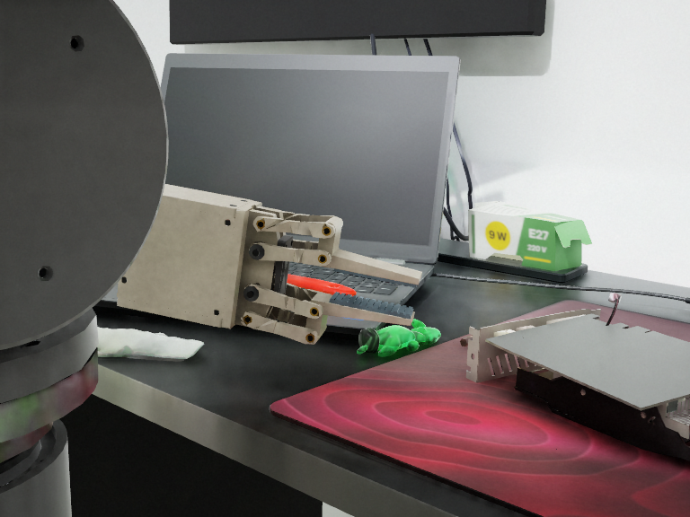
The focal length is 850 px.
camera-to-green white carton seen at 554,236 distance (inches): 36
measured depth of the green figurine seen at 379,337 (inches): 26
the dark cable seen at 542,284 ↔ the green white carton seen at 554,236 distance (inches): 4
the green figurine seen at 379,337 to the grey computer component seen at 656,375 straight line (inches): 9
